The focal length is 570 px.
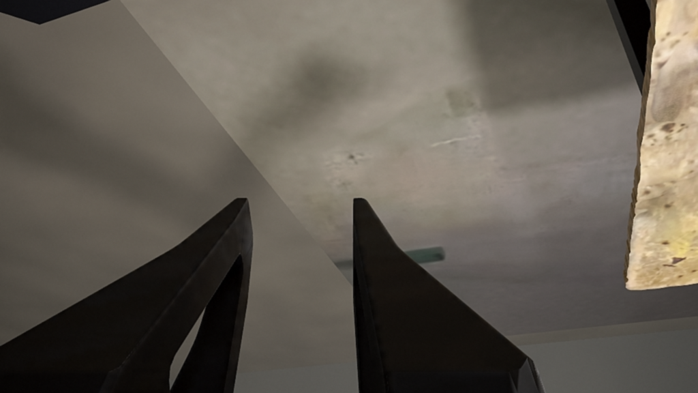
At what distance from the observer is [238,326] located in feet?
0.428

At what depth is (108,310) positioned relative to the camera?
0.083 m

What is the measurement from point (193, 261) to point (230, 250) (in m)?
0.020

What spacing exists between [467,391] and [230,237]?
2.67 inches

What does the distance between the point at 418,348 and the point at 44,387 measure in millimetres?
45

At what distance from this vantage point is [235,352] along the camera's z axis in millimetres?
128

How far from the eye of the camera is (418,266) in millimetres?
98

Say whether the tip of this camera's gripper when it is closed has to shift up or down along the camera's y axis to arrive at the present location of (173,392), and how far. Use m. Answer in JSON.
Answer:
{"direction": "down", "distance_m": 0.035}

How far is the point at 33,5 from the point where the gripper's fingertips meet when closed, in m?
1.220

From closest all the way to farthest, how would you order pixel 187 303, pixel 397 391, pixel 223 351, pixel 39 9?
1. pixel 397 391
2. pixel 187 303
3. pixel 223 351
4. pixel 39 9

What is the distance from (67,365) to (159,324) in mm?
14

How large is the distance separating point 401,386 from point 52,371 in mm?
42

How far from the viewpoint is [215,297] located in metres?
0.129

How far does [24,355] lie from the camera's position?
71 mm

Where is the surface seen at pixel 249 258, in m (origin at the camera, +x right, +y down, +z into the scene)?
(-0.025, 0.015, 0.141)

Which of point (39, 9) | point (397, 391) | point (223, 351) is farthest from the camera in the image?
point (39, 9)

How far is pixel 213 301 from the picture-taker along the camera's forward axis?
0.129 metres

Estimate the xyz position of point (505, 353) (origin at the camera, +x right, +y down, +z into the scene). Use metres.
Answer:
(0.020, 0.020, 0.072)

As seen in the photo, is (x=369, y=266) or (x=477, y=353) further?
(x=369, y=266)

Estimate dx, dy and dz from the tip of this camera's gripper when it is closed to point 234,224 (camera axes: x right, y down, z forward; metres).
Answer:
(-0.013, 0.000, -0.021)

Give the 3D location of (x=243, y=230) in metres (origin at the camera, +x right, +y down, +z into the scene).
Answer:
(-0.025, 0.008, 0.133)

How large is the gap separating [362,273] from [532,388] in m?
0.039

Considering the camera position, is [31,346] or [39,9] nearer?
[31,346]

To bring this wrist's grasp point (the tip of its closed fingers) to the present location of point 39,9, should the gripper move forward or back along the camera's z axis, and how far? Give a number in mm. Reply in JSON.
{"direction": "forward", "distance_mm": 988}

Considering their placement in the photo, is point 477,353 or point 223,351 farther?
point 223,351

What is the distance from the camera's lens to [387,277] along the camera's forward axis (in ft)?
0.308

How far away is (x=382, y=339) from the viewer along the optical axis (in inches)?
2.96
